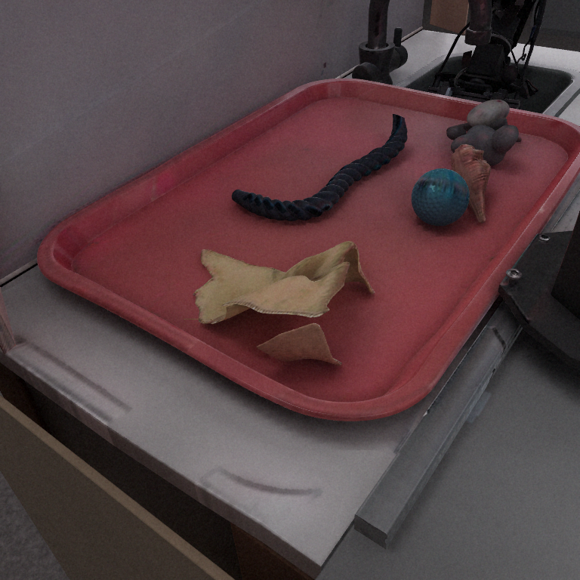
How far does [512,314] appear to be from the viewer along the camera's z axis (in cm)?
34.4

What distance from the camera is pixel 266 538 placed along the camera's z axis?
0.872ft

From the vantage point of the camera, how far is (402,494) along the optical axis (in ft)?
0.842

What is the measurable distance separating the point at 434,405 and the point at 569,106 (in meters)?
0.451

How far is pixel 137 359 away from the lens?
34.5cm

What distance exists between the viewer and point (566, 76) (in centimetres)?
66.2

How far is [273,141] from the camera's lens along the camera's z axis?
21.79 inches

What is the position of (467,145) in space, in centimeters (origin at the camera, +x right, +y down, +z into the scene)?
(14.2, -11.6, 46.3)

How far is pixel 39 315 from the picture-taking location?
380mm

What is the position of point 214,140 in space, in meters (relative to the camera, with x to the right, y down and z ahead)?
(-0.069, -0.137, 0.528)

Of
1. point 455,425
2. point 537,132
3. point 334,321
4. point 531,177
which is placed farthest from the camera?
point 537,132

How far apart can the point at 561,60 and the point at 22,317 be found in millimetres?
676

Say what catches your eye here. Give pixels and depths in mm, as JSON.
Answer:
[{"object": "dark blue twisted cord", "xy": [260, 208], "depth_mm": 440}, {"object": "yellow cloth", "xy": [244, 287], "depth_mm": 381}, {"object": "gray animal", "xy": [486, 136], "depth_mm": 481}, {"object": "blue ball", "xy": [448, 197], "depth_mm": 401}, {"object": "brown seashell", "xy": [477, 183], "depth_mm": 436}]

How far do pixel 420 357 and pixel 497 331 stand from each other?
55 mm

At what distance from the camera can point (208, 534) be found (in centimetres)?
32.6

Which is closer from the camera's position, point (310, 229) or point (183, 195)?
point (310, 229)

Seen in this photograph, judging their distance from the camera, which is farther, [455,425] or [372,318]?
[372,318]

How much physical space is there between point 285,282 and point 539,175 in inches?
11.02
